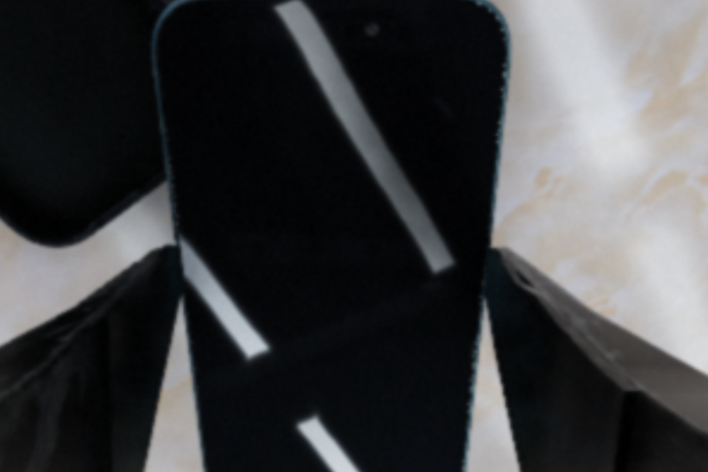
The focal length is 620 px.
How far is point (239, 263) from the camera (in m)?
0.140
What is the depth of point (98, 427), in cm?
10.3
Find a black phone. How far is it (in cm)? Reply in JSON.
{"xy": [368, 98], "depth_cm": 12.4}
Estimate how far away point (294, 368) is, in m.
0.151
